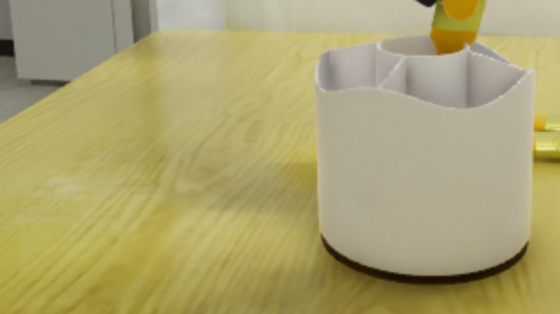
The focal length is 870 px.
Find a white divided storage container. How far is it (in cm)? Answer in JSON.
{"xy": [418, 146], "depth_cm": 44.2}
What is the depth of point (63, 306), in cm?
45.3
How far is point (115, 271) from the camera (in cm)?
48.7
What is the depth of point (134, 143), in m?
0.690
